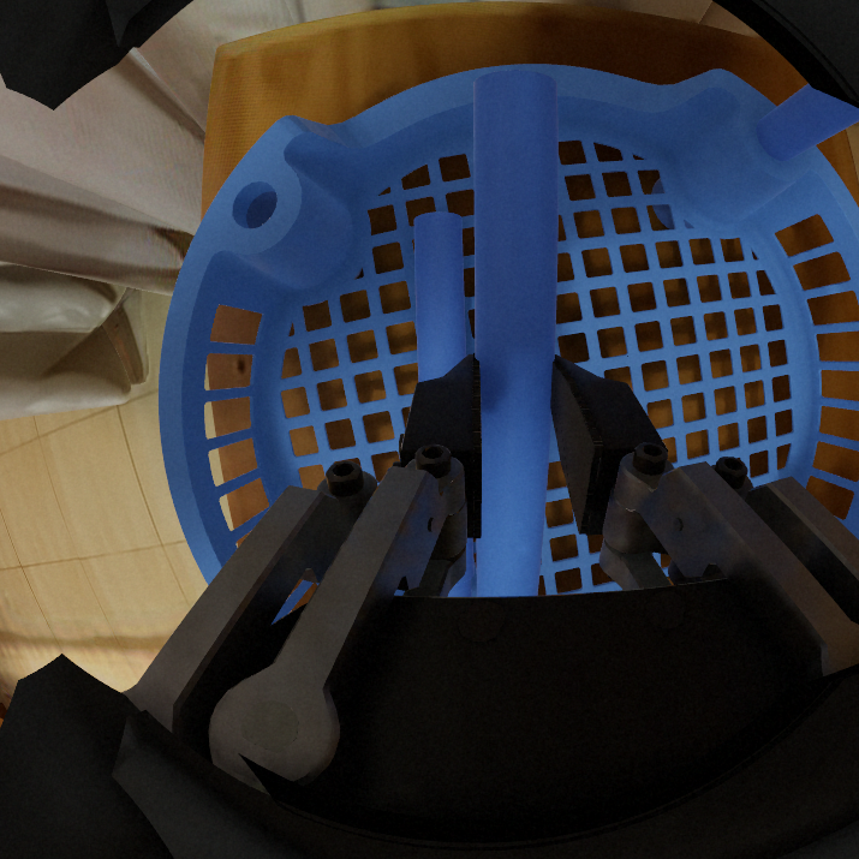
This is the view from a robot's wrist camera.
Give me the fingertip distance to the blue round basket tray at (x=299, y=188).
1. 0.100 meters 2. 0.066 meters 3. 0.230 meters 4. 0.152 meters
1

